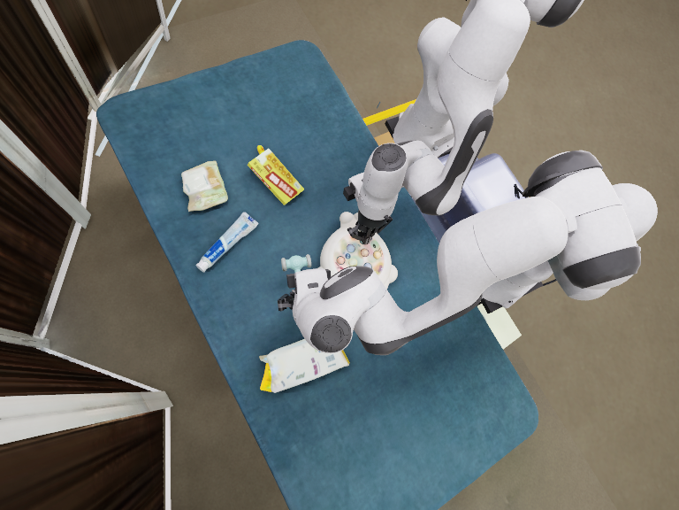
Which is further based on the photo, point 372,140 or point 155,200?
point 372,140

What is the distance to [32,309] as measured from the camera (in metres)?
1.517

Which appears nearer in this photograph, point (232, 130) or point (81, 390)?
point (81, 390)

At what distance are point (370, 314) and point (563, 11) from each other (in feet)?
1.969

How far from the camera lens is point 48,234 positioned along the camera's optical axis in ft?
5.043

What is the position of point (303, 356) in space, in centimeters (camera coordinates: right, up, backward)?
(-8.9, -25.2, -106.9)

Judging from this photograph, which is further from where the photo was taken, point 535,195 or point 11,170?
point 11,170

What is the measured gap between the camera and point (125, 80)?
1.973m

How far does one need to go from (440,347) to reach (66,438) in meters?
0.883

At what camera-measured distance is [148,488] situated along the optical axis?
1.275 m

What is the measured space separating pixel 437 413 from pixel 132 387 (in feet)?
3.358

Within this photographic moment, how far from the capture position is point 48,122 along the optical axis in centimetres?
145.9

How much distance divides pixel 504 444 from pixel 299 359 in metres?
0.605

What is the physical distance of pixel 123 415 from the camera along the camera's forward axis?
3.402 ft

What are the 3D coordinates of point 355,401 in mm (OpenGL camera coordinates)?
(42, -379, -1113)

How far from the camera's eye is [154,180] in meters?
1.179

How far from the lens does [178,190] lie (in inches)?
46.59

